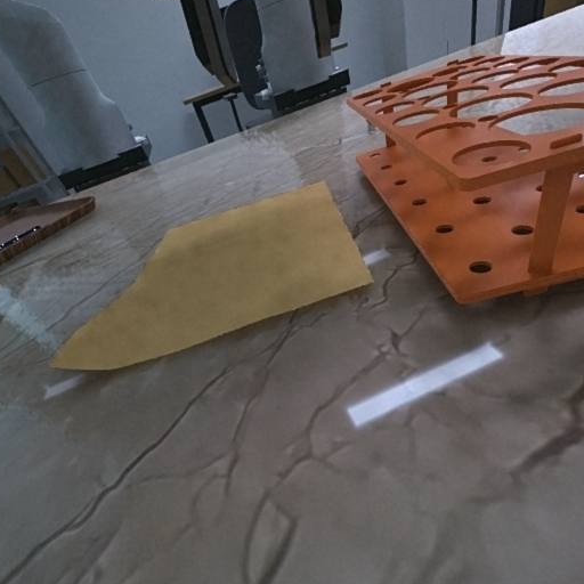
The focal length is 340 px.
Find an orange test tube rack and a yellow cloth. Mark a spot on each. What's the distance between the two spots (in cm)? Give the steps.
Orange test tube rack: pixel (508, 254), depth ~ 12.9 cm
Yellow cloth: pixel (175, 288), depth ~ 20.6 cm
Offset across the image ~ 15.7 cm
Depth offset = 20.6 - 12.9 = 7.7 cm
Total distance = sqrt(offset across the image**2 + depth offset**2) = sqrt(15.7**2 + 7.7**2) = 17.5 cm
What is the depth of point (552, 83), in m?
0.139
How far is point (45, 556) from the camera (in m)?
0.100
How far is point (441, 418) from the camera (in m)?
0.099
